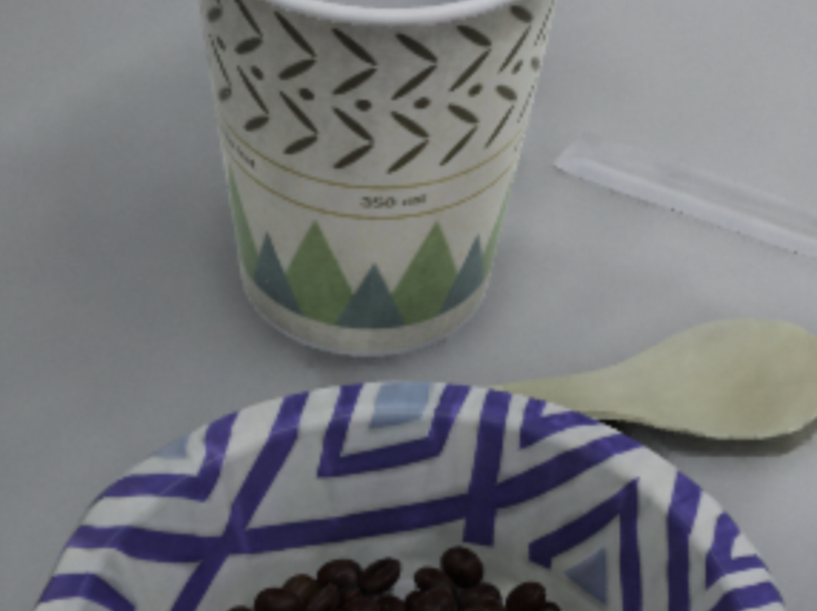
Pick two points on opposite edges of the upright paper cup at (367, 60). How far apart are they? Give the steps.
Real size ≈ 7.5 cm
Endpoints: (211, 90), (551, 25)
Apparent size = √((551 - 211)² + (90 - 25)²) = 346 px
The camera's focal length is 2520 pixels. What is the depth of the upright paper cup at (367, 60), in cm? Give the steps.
Distance from the camera = focal length × real size / apparent size = 2520 × 7.5 / 346 = 54.6 cm
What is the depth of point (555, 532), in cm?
52.7
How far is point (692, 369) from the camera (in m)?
0.586
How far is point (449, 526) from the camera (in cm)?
53.3
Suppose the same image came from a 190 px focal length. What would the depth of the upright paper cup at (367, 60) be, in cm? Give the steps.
Distance from the camera = focal length × real size / apparent size = 190 × 7.5 / 346 = 4.1 cm
